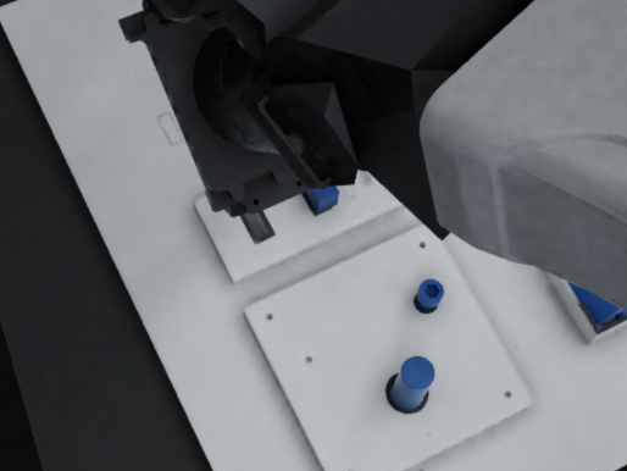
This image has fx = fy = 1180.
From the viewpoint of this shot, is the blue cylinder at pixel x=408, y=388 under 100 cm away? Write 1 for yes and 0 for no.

1

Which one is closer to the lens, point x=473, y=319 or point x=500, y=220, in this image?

point x=500, y=220

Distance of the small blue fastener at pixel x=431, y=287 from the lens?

It's roughly 60.3 cm from the lens.

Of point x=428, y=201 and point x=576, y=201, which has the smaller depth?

Looks like point x=576, y=201.

